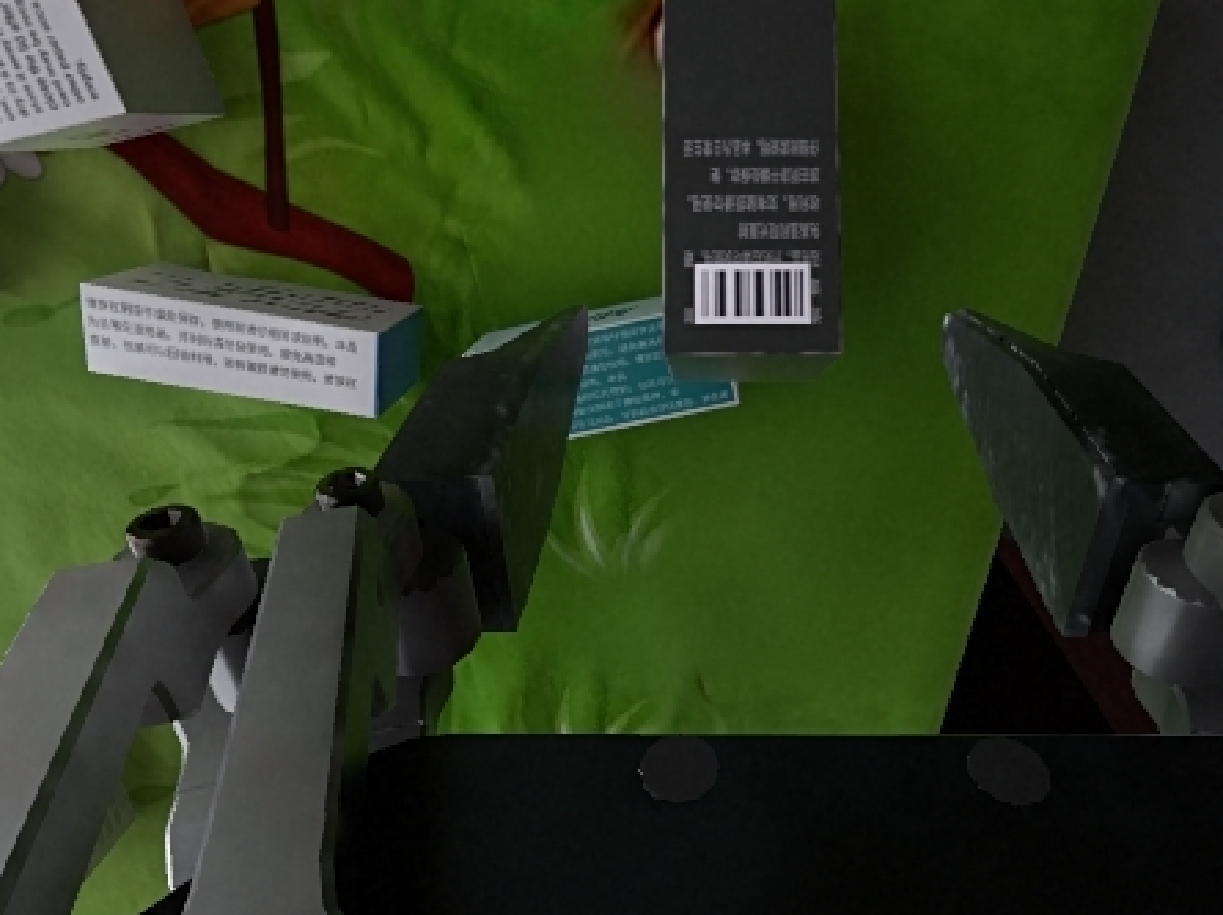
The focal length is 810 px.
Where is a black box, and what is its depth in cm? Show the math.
Location: (765, 251)
Edge pixels: (663, 184), (840, 184)
Apparent size = 840 - 663 = 177 px
Actual size ≈ 3.7 cm
Distance from the camera = focal length · actual size / apparent size = 810 · 3.7 / 177 = 16.9 cm
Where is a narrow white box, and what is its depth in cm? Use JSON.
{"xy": [287, 364], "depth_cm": 20.3}
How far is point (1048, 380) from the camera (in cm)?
9.6
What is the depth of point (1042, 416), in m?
0.093
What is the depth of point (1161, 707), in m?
0.078
